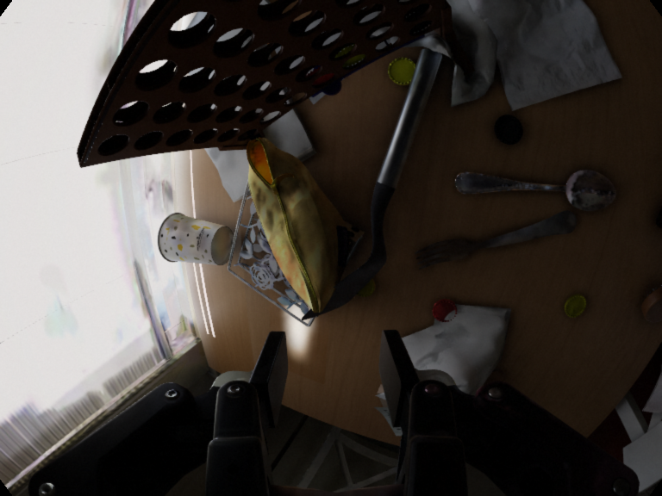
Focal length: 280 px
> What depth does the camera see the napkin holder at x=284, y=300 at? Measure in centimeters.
~38.4 centimeters
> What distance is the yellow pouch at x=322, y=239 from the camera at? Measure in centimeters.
~27.9 centimeters
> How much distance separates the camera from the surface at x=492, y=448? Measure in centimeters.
~6.2 centimeters
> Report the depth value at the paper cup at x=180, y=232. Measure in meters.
~0.386 meters
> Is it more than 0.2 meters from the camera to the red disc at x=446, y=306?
yes
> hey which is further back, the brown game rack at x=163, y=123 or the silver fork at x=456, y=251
the silver fork
